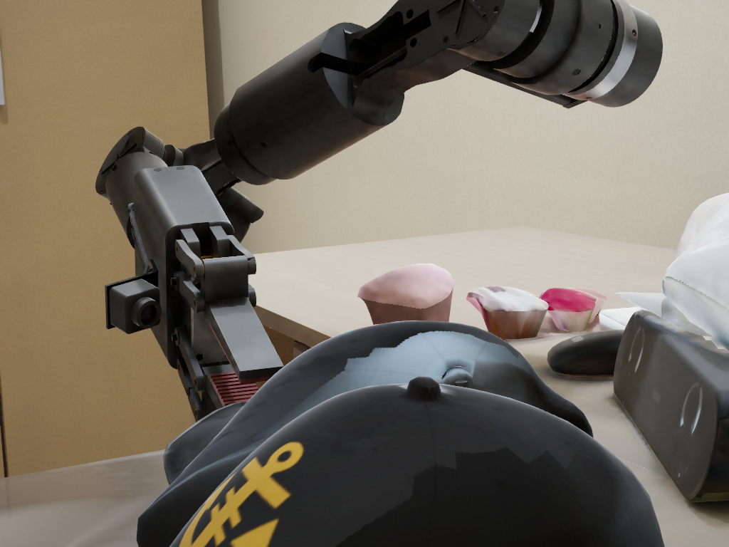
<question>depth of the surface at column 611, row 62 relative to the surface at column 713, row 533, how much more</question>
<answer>286 millimeters</answer>
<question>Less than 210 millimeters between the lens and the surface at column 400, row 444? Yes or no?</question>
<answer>no</answer>
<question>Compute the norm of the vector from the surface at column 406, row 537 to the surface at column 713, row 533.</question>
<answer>278 millimeters</answer>
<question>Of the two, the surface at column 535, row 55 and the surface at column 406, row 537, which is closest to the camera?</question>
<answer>the surface at column 406, row 537</answer>
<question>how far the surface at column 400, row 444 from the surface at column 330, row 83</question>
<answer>542 millimeters</answer>
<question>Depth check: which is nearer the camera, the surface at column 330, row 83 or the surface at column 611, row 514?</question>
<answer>the surface at column 611, row 514</answer>
